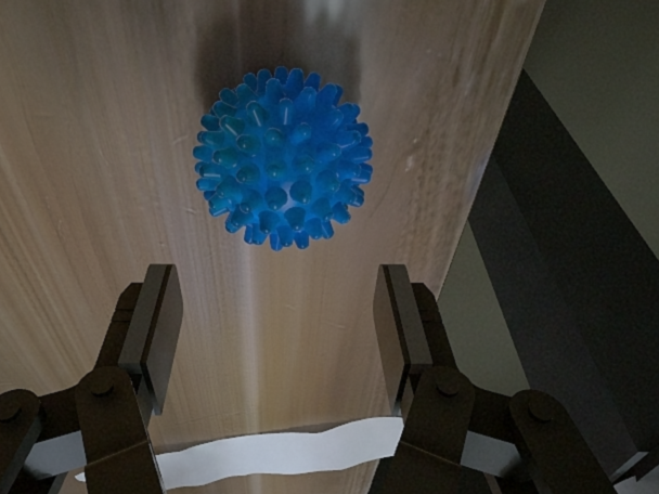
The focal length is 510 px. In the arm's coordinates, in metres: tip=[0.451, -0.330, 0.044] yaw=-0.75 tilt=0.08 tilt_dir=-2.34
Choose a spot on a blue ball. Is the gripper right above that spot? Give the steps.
Blue ball: pixel (282, 186)
Spot straight below the gripper: (279, 211)
Error right in the picture ≈ 0.002 m
Error up in the picture ≈ 0.010 m
Picture right, in the arm's axes = (cos(yaw), sin(yaw)) = (cos(-0.75), sin(-0.75)) = (0.732, -0.682)
Picture up, in the arm's axes = (-sin(yaw), cos(yaw)) = (0.682, 0.732)
Move = error right · picture right + error up · picture up = 0.002 · (0.732, -0.682) + 0.010 · (0.682, 0.732) = (0.008, 0.006) m
Goal = tip + move = (0.451, -0.330) + (0.008, 0.006) = (0.459, -0.324) m
Length of the move = √(0.008² + 0.006²) = 0.010 m
Lined up (within 0.02 m)? 0.010 < 0.02, so yes
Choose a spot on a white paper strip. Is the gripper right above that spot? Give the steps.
White paper strip: pixel (268, 455)
Spot straight below the gripper: (279, 211)
Error right in the picture ≈ -0.013 m
Error up in the picture ≈ -0.332 m
Picture right, in the arm's axes = (cos(yaw), sin(yaw)) = (cos(-0.75), sin(-0.75)) = (0.732, -0.682)
Picture up, in the arm's axes = (-sin(yaw), cos(yaw)) = (0.682, 0.732)
Move = error right · picture right + error up · picture up = -0.013 · (0.732, -0.682) + (-0.332) · (0.682, 0.732) = (-0.236, -0.234) m
Goal = tip + move = (0.451, -0.330) + (-0.236, -0.234) = (0.215, -0.564) m
Length of the move = √((-0.236)² + (-0.234)²) = 0.332 m
Lined up (within 0.02 m)? 0.332 ≥ 0.02, so no
